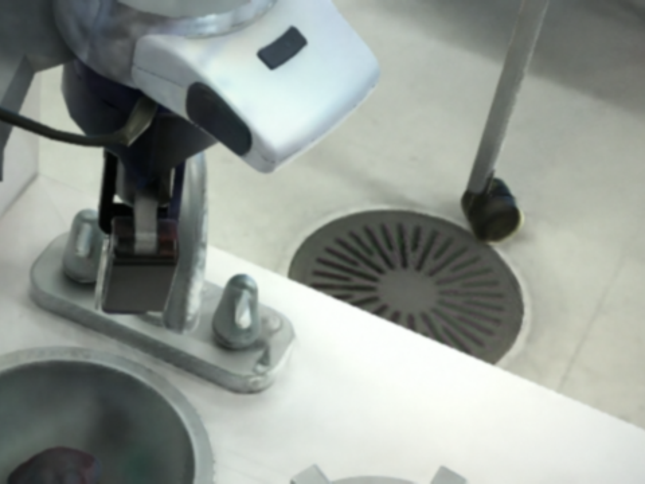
Quick one: depth of the toy tap knob at (x=242, y=293)?
That's 97.4cm.
What's the 3D distance the spot at pixel (x=602, y=320) to the spot at pixel (x=528, y=184)?
Approximately 19.3cm.
I want to know how far the spot at pixel (x=126, y=261) is from the camera.
It's 72.8cm away.
Distance of the spot at pixel (x=81, y=327) from the lens?
I'd estimate 101.4cm.
If you measured straight from the toy tap knob at (x=242, y=293) to the spot at pixel (x=524, y=234) with a ruler, what would you get?
Around 84.4cm, point to point.
Which is the closer of the two, the spot at pixel (x=109, y=155) or the spot at pixel (x=524, y=234)?
That would be the spot at pixel (x=109, y=155).
Estimate the true distance between the spot at pixel (x=126, y=261) and the spot at pixel (x=321, y=399).
It's about 29.5cm.
Where along the depth axis is the spot at pixel (x=602, y=320), counting from the camera?
Looks like 170.9cm.
